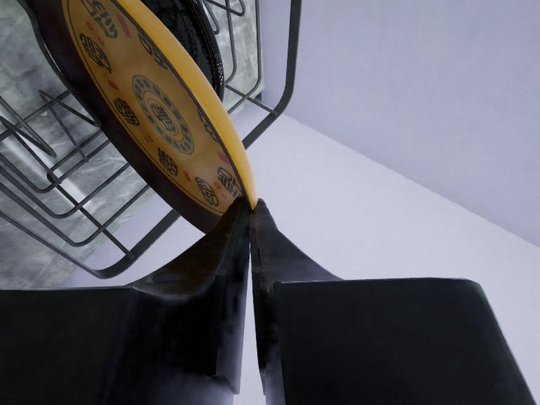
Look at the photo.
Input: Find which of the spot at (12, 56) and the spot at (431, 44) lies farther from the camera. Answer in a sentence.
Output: The spot at (431, 44) is farther.
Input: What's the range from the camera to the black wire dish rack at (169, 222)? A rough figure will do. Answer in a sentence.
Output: It's about 11 inches away.
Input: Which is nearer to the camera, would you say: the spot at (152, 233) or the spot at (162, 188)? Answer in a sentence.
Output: The closer one is the spot at (162, 188).
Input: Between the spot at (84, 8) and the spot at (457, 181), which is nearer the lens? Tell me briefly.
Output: Closer: the spot at (84, 8)
